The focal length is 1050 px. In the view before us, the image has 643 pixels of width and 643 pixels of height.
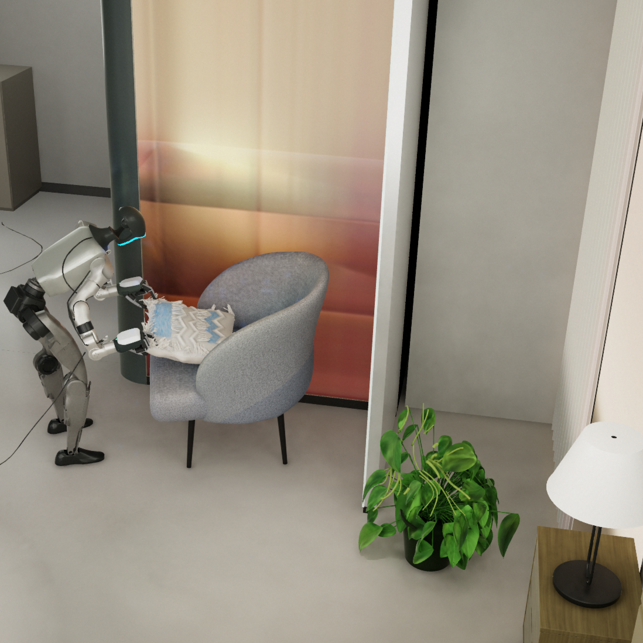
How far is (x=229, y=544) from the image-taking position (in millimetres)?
3978

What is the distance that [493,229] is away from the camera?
4.524 meters

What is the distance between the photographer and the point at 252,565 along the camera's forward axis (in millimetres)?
3868

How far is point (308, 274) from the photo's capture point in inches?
173.89

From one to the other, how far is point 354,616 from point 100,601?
889 millimetres

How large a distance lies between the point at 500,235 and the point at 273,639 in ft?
6.541

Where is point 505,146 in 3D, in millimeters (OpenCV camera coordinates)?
(766, -729, 4364)

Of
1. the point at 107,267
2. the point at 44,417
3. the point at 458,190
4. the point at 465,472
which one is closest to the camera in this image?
the point at 465,472

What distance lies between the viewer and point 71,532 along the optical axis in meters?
4.012

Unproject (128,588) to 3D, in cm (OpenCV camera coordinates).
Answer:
(-68.9, 95.2, 373.2)

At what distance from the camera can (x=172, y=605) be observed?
3.657 metres

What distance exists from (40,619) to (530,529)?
1.883 metres

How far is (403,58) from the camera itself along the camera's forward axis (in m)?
3.404

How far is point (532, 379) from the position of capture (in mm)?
4794

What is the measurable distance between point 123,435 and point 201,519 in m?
0.728

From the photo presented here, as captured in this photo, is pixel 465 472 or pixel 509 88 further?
pixel 509 88

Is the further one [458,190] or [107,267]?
[458,190]

